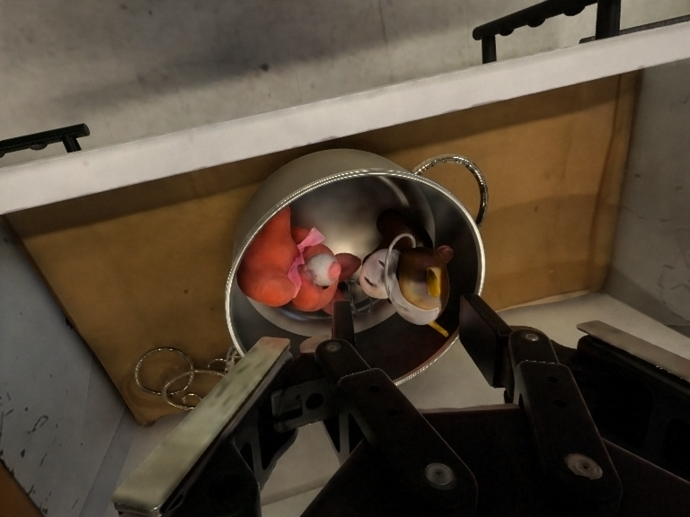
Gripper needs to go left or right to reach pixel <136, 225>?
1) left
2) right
1)

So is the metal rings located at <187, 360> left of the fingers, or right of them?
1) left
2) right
1)

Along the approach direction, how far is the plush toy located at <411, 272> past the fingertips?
1.9 cm

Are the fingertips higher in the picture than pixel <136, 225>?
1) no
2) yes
1)

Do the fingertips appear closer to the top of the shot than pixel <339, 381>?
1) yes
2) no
1)

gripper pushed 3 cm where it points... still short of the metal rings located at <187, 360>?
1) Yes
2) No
1)

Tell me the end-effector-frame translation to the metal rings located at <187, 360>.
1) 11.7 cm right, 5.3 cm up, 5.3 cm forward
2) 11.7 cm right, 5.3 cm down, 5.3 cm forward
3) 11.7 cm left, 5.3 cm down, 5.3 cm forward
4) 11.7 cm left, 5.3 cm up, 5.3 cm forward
3)

